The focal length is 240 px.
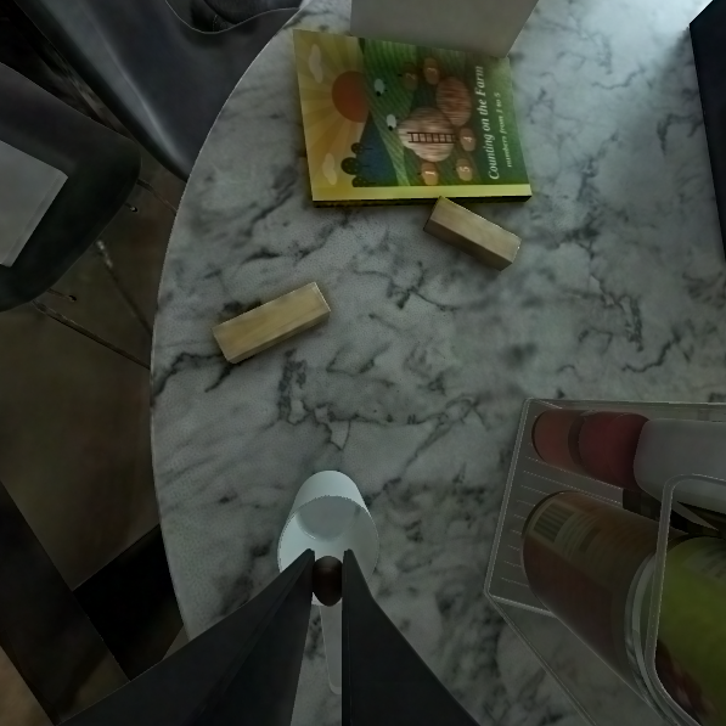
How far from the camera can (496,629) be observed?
0.170 metres

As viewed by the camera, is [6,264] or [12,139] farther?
[12,139]

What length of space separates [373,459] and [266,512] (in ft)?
0.259

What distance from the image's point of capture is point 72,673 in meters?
0.190

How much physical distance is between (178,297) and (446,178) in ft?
0.760

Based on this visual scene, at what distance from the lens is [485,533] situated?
0.583ft

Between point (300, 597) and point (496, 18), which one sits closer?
point (300, 597)

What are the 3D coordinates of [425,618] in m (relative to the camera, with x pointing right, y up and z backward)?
(0.041, -0.173, -0.163)

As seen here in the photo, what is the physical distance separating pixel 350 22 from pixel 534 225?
0.242 meters

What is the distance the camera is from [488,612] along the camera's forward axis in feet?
0.559

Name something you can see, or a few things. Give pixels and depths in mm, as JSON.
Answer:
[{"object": "clear plastic bin", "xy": [583, 538], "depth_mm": 128}, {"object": "wooden block", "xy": [476, 241], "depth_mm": 193}, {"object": "book", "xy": [443, 129], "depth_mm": 208}, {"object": "chair", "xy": [114, 164], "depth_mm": 440}]

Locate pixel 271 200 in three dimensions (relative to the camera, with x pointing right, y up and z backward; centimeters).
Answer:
(-7.3, 12.7, -18.5)

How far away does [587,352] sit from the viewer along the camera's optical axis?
214mm

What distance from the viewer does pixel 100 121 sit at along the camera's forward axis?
772 mm

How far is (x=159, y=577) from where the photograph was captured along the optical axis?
0.325m

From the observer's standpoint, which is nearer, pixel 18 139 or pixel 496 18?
pixel 496 18

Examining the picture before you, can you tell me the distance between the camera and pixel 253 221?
180 millimetres

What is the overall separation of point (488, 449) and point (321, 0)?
421 mm
